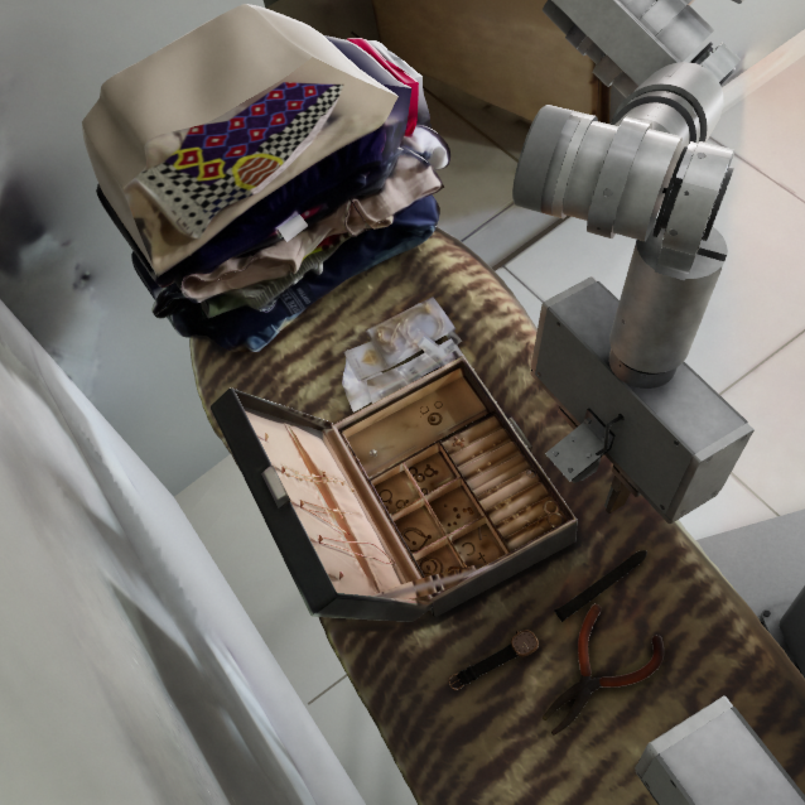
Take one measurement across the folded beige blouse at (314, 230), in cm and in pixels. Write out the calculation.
Actual size: about 29.6 cm
Opposite edges: (190, 301), (430, 165)
Size in the image = sqrt((430 - 190)^2 + (301 - 165)^2) = 276 px
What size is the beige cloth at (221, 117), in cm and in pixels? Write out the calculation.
Actual size: about 27.2 cm
Opposite edges: (106, 196), (331, 43)
Size in the image = sqrt((331 - 106)^2 + (196 - 43)^2) = 272 px
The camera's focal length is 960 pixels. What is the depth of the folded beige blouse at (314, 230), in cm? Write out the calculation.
Depth = focal length * actual size / size in the image = 960 * 29.6 / 276 = 103.0 cm
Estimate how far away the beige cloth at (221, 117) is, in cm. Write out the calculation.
Depth = focal length * actual size / size in the image = 960 * 27.2 / 272 = 96.0 cm
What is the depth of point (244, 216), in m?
0.944
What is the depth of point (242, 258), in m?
0.995
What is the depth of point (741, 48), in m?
1.977
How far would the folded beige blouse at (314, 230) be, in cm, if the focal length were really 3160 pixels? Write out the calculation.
Depth = focal length * actual size / size in the image = 3160 * 29.6 / 276 = 338.9 cm
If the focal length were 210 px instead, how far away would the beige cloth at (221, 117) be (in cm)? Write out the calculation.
Depth = focal length * actual size / size in the image = 210 * 27.2 / 272 = 21.0 cm
